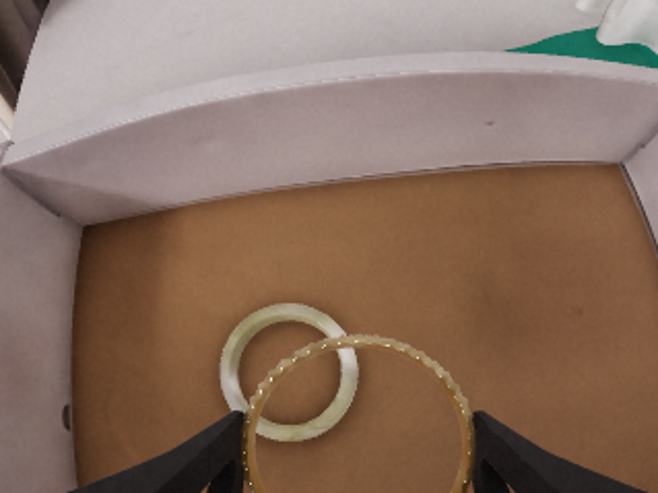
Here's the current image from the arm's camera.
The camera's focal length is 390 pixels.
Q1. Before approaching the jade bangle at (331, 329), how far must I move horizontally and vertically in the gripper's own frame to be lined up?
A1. Left by 15 millimeters; down by 23 millimeters

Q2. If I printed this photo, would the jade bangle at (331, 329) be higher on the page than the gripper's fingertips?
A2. Yes

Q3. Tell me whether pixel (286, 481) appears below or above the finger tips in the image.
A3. Below

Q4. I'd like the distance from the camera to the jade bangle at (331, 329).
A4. 212 millimeters

